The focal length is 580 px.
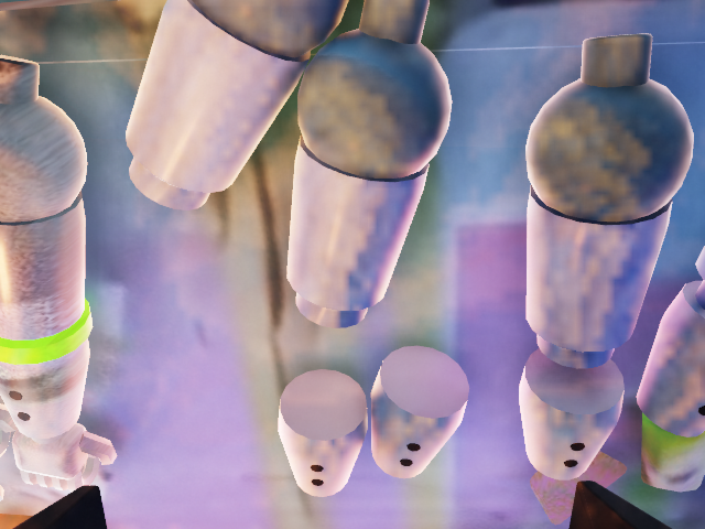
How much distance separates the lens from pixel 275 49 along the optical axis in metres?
0.125

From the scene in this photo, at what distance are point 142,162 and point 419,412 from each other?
0.343 feet

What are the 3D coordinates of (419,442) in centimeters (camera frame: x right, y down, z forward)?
(2.1, 5.5, 17.9)

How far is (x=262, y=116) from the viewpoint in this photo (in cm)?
13.8

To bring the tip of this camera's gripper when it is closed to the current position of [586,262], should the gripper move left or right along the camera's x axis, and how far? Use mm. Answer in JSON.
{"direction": "right", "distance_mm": 59}

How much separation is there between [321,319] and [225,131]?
5.9 centimetres

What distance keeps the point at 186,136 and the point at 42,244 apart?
0.182 ft

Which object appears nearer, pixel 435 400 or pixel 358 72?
pixel 358 72

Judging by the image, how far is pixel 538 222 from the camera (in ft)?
0.480

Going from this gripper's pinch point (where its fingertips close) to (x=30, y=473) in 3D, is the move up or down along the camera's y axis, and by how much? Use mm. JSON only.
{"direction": "down", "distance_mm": 33}

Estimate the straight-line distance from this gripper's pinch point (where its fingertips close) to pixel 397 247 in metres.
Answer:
0.068

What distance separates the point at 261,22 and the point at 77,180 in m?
0.073

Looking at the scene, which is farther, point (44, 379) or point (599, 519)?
point (44, 379)

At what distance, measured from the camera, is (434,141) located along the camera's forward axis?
0.133 meters

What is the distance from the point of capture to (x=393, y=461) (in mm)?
193

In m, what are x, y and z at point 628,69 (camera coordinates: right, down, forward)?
(0.060, -0.042, 0.126)

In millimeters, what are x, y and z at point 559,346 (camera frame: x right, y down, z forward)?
(57, 23, 161)

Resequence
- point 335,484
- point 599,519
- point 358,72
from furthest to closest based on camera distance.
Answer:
point 335,484 → point 358,72 → point 599,519

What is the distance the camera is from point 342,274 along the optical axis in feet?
0.493

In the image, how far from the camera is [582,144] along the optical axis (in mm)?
127

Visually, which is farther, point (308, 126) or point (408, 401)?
point (408, 401)

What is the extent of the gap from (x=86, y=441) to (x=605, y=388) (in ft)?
0.599

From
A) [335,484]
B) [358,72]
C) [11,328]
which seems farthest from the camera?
[335,484]

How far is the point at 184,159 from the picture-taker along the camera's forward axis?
139mm

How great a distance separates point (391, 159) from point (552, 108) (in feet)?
0.133

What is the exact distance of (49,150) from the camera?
146 millimetres

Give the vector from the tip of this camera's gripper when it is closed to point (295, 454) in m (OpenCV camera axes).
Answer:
(-0.016, 0.015, 0.078)
